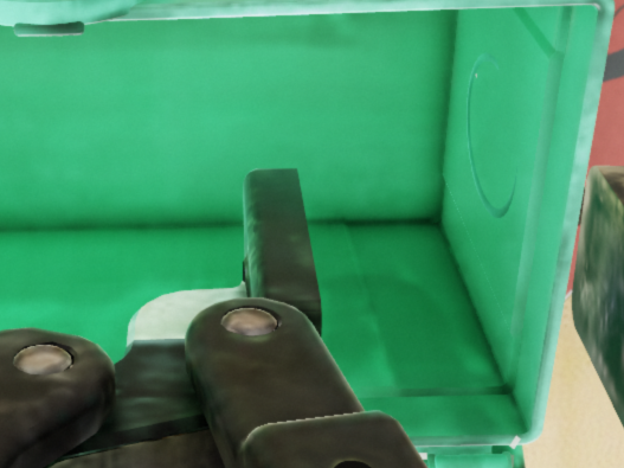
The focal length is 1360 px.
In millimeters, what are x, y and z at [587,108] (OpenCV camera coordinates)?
(36, -16, 180)

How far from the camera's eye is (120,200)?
248 millimetres

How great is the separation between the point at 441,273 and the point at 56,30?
10.1cm

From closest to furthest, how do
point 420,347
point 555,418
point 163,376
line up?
1. point 163,376
2. point 420,347
3. point 555,418

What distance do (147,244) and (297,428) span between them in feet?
0.492

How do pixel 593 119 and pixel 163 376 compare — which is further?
pixel 593 119

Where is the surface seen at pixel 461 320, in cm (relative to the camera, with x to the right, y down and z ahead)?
(2.5, 1.5, 23.3)

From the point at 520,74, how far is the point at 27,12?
0.245 ft

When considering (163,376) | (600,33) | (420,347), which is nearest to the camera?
(163,376)

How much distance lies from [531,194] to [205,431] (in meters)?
0.093

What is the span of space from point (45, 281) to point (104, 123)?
30 millimetres

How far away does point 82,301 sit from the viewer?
23.3 cm

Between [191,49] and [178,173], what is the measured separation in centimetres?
2.5

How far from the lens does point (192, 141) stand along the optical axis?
0.796ft

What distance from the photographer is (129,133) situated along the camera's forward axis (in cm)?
24.1

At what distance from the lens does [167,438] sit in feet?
0.385

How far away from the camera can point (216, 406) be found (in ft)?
0.367

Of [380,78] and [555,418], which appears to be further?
[555,418]

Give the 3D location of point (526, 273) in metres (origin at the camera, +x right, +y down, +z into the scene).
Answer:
(0.032, 0.006, 0.207)

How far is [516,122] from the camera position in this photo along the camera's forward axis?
0.203 meters

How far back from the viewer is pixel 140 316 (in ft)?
0.442

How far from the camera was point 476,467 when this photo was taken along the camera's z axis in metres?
0.211

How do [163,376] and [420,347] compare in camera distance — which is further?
[420,347]
